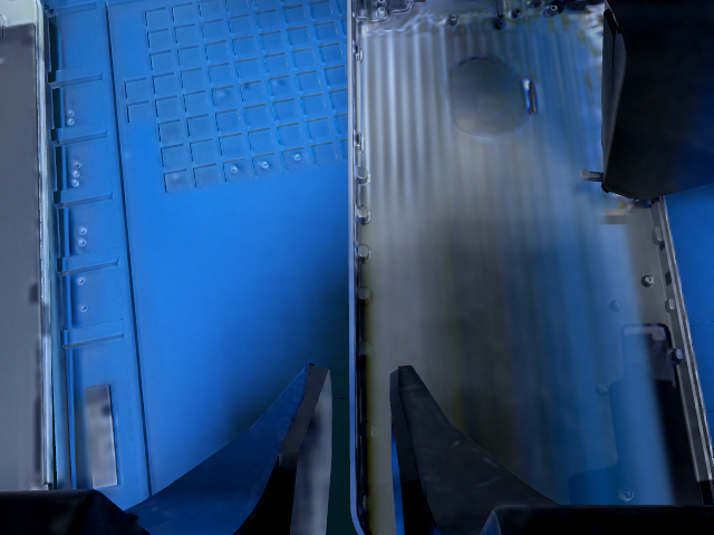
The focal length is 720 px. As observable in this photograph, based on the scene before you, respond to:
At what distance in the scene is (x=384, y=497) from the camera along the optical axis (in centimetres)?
15.4

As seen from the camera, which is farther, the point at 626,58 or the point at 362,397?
the point at 362,397

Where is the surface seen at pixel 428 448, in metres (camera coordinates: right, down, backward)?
(0.010, 0.024, -0.097)

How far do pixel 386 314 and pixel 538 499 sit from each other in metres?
0.094

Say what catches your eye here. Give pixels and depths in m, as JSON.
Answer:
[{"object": "flat grey strip", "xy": [102, 479], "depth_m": 0.158}]

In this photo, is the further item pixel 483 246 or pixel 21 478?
pixel 483 246

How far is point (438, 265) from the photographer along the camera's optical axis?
17.5cm

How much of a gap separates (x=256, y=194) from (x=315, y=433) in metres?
0.087

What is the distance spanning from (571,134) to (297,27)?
8.3 centimetres

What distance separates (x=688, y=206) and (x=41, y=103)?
0.546 ft

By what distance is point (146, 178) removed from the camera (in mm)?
189

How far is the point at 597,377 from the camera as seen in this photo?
0.539ft

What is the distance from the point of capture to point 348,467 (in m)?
0.161

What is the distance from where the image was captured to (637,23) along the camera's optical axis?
0.087 m

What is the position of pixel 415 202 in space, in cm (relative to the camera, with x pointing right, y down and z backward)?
(1.5, -1.6, -18.2)

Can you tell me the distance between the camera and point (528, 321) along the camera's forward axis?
17.0 centimetres

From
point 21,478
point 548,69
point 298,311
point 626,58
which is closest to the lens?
point 626,58

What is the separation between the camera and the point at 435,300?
0.172 m
